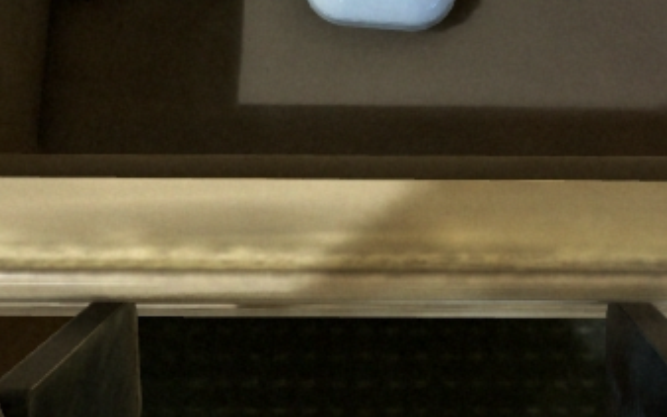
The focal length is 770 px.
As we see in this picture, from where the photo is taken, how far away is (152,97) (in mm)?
238

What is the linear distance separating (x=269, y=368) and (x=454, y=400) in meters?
0.183

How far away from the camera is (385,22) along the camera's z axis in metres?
0.223

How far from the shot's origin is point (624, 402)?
0.364ft

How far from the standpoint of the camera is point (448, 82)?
23.3 cm

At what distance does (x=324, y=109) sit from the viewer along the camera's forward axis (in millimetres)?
234

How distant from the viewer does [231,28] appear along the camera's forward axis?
0.787 feet

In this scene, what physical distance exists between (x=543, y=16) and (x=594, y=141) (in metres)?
0.042

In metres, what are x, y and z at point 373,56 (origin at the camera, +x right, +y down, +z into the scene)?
(0.013, -0.047, 0.236)

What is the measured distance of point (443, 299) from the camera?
0.114m

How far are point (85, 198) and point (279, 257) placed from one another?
0.097 feet

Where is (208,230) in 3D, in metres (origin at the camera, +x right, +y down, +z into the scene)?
(-0.018, 0.003, 0.115)

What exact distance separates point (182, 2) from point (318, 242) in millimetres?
153

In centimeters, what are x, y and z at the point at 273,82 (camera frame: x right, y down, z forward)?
(-1.8, -3.9, 23.6)

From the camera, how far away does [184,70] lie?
0.239 m

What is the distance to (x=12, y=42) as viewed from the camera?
0.222m
